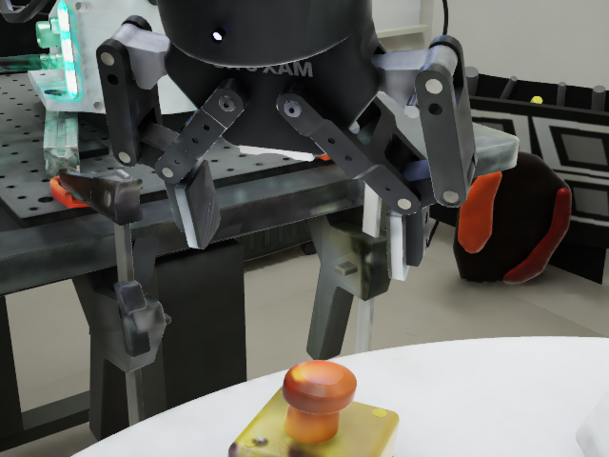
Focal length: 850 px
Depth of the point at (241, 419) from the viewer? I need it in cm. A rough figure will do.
55
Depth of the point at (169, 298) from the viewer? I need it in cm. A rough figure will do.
68
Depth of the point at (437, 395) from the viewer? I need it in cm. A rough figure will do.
58
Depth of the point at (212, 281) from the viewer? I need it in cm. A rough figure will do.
70
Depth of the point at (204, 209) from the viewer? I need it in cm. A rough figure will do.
37
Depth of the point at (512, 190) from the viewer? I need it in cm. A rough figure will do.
215
